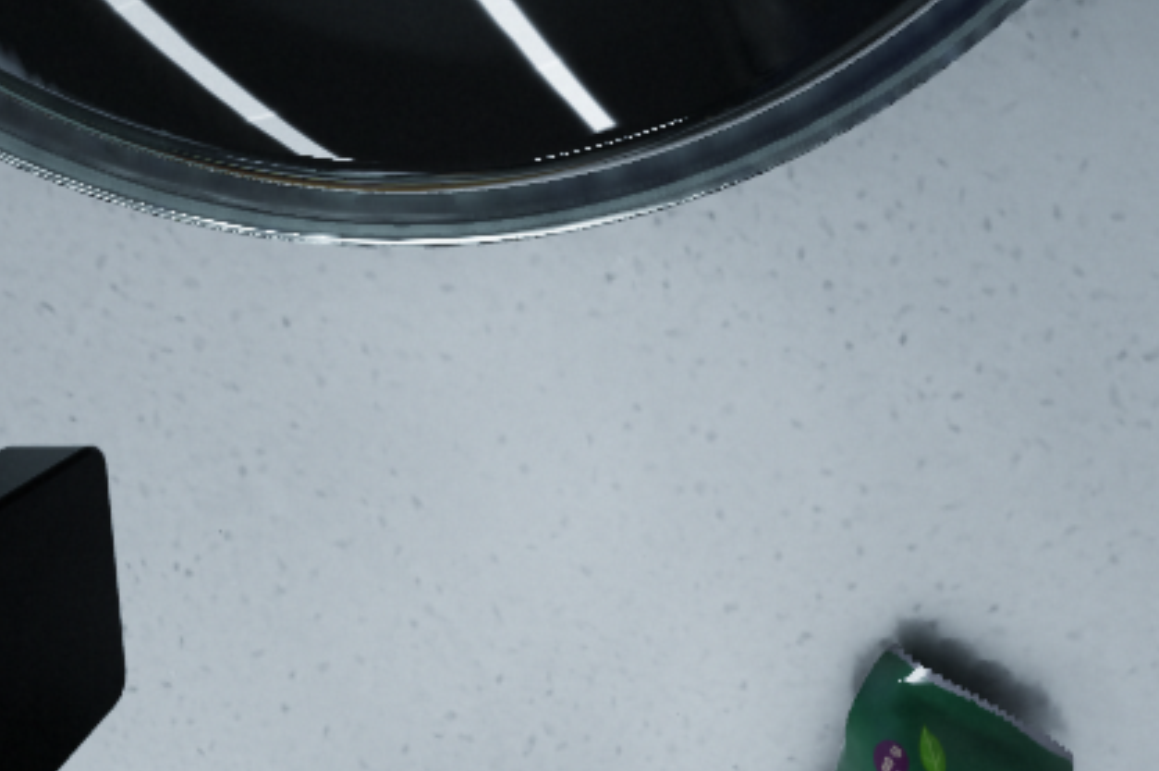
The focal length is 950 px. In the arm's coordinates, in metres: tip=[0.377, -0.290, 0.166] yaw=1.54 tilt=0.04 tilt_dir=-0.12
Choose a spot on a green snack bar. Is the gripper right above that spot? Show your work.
Green snack bar: pixel (946, 766)
Going straight down, the gripper lands at: (661, 232)
Offset right in the image ≈ 0.066 m
Offset up in the image ≈ -0.121 m
Image right, in the arm's axes = (cos(yaw), sin(yaw)) = (cos(1.54), sin(1.54)) = (0.031, 1.000)
Image up, in the arm's axes = (-sin(yaw), cos(yaw)) = (-1.000, 0.031)
Move = offset right * image right + offset up * image up = 0.066 * (0.031, 1.000) + (-0.121) * (-1.000, 0.031) = (0.123, 0.062) m
Goal = tip + move = (0.377, -0.290) + (0.123, 0.062) = (0.500, -0.228) m
Distance to move = sqrt(0.123^2 + 0.062^2) = 0.138 m
Lined up (within 0.02 m)? 0.138 >= 0.02, so no
